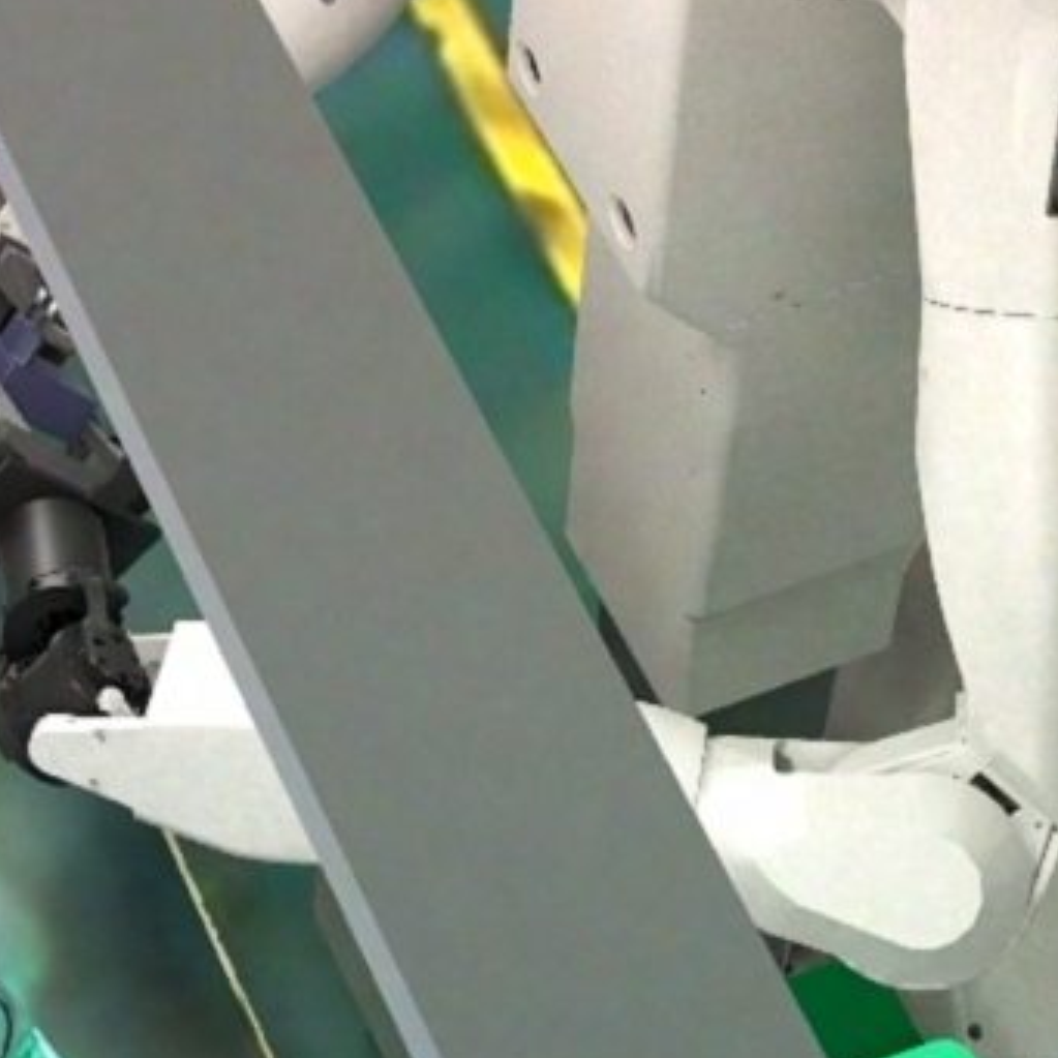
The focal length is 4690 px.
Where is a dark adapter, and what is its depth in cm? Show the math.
Pixel: (41, 395)
Endpoints: (3, 329), (83, 427)
Span in the image = sqrt((83 - 3)^2 + (427 - 329)^2) = 127 px
Actual span ≈ 6.9 cm
Depth = focal length * actual span / span in the image = 4690 * 6.9 / 127 = 254.8 cm
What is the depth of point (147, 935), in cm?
272.9
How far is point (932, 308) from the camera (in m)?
2.284
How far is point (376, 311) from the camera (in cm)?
162.0
